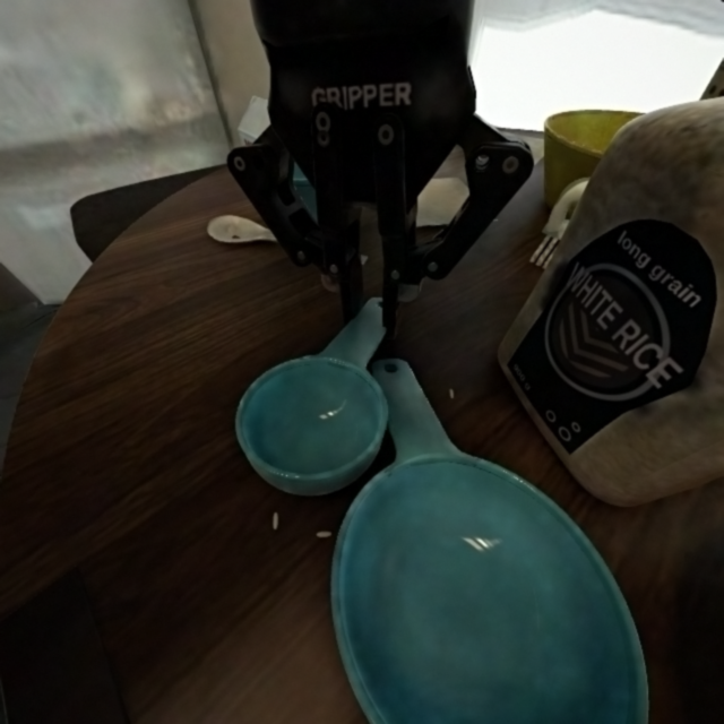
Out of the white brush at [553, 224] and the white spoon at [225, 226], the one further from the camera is the white spoon.
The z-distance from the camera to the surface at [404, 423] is one hundred thirty-one millimetres.
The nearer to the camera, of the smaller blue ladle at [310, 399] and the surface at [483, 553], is the surface at [483, 553].
